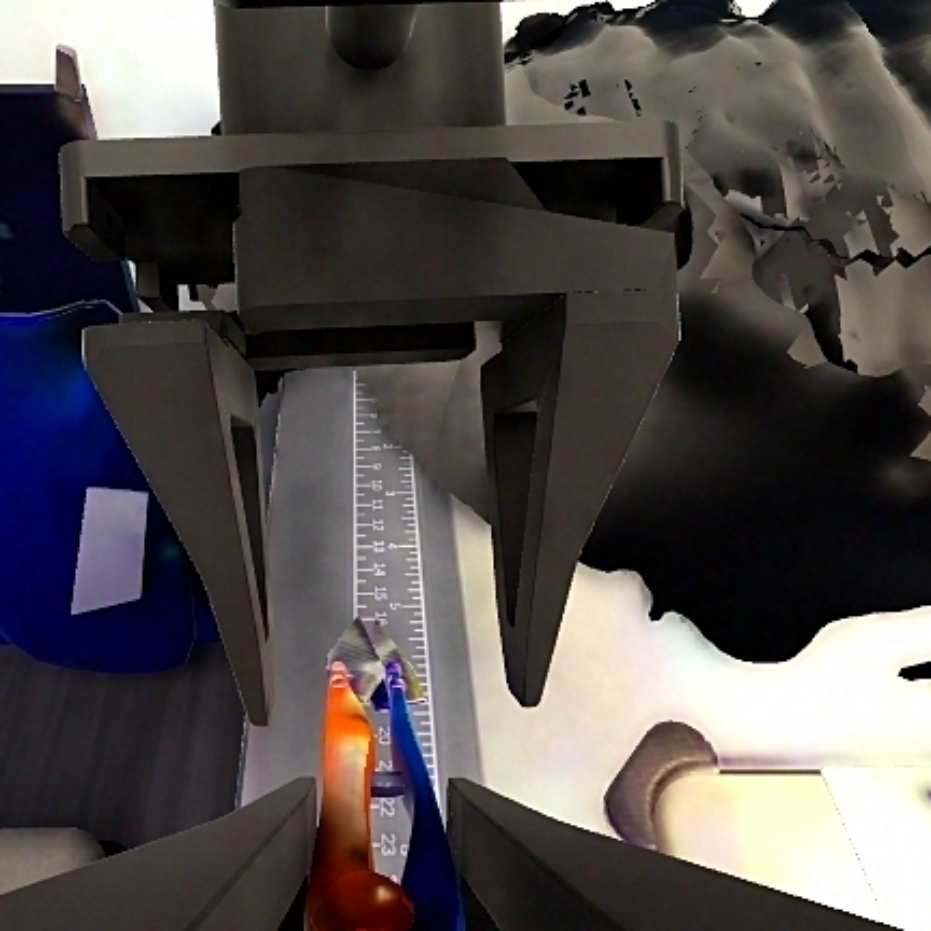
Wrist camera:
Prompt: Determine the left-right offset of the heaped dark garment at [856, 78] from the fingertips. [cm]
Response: right by 23.4 cm

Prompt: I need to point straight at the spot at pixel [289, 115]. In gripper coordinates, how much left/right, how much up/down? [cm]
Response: left by 1.5 cm; up by 10.9 cm

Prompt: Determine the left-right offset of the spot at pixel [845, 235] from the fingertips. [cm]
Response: right by 20.0 cm

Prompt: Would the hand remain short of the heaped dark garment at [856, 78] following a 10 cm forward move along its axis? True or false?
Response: true

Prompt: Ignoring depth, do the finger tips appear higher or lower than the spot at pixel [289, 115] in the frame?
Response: lower

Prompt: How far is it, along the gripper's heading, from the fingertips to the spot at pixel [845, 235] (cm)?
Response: 20.8 cm

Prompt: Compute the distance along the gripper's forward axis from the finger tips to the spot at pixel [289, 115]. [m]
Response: 0.023 m

